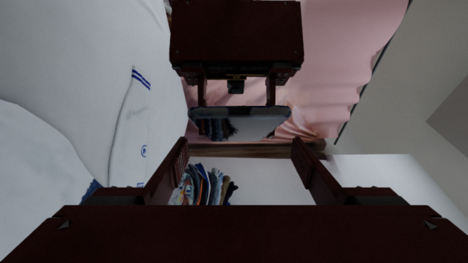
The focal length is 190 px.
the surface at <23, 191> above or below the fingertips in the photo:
Below.
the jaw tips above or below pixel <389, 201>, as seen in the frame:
Above.
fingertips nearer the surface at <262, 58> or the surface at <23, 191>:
The surface at <262, 58>.
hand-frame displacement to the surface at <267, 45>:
3.5 centimeters to the right; 8.4 centimeters up; 9.9 centimeters forward.
